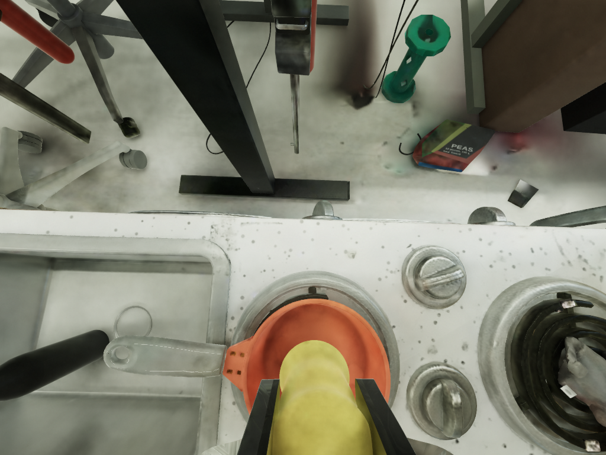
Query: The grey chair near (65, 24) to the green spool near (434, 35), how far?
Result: Approximately 118.4 centimeters
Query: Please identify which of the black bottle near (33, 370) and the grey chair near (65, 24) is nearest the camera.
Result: The black bottle
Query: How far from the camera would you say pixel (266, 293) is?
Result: Approximately 16.7 centimeters
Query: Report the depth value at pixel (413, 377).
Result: Approximately 16.7 centimeters
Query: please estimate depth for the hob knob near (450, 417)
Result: Approximately 14.9 centimeters
